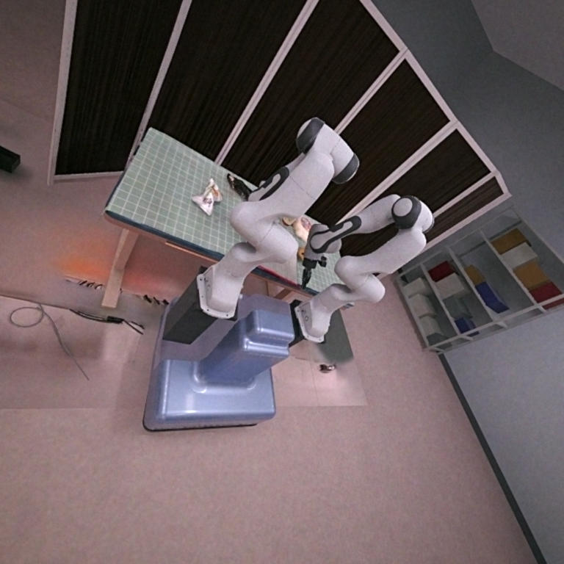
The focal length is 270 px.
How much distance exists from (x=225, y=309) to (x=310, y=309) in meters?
0.43

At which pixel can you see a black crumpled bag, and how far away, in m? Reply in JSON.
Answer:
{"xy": [241, 189], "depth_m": 1.578}

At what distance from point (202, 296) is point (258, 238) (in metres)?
0.34

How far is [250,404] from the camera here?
140.4 cm

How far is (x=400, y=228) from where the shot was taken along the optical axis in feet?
3.27

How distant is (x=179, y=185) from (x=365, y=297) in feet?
3.35

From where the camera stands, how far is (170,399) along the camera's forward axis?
118.1 cm

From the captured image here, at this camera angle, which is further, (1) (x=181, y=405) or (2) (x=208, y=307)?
(1) (x=181, y=405)

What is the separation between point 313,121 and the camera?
78.3cm

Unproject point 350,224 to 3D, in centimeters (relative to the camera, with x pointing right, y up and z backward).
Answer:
(29.2, 24.5, -113.3)

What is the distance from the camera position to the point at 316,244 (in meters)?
1.21

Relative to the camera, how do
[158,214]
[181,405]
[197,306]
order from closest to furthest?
[197,306] < [158,214] < [181,405]

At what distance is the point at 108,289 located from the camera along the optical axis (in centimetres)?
152.2

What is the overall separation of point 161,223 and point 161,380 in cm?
70.0

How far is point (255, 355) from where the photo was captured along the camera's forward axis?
1127 mm

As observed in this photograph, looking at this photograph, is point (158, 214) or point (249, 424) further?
point (249, 424)

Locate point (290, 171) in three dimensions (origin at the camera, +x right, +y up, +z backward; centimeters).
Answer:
(3.1, 40.8, -98.6)

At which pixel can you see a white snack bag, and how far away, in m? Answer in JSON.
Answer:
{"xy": [213, 194], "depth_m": 1.308}

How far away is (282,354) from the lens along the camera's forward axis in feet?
3.94
